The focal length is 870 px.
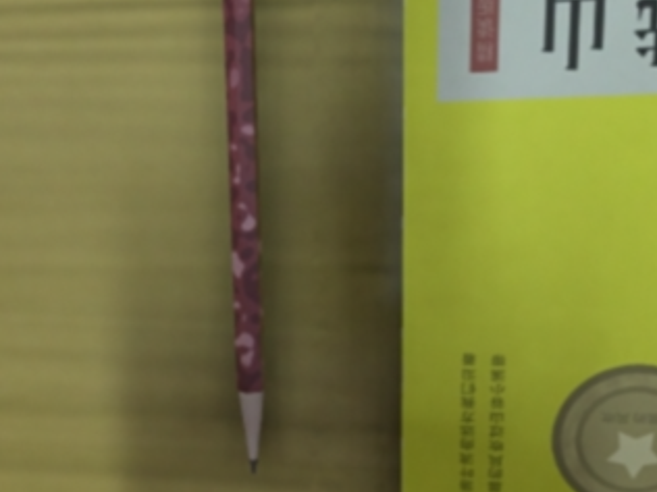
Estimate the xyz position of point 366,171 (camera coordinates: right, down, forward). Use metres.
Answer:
(0.008, -0.017, 0.204)

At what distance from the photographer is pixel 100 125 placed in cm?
20.7

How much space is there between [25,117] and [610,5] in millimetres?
132

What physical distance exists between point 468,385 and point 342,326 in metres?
0.03

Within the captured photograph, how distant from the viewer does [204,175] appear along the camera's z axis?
207 mm

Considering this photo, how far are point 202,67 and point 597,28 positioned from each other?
84mm

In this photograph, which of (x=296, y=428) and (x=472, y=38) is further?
(x=296, y=428)

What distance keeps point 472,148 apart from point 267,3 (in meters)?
0.06

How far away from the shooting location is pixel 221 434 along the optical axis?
21.7 centimetres

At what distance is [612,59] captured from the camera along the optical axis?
0.607ft

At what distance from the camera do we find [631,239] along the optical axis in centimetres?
19.1

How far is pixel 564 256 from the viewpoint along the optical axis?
0.19m

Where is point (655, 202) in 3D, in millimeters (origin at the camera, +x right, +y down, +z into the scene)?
(66, -9, 189)

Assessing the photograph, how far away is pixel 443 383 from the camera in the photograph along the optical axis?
0.20m

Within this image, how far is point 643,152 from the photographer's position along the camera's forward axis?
0.19 m

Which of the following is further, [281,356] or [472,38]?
[281,356]
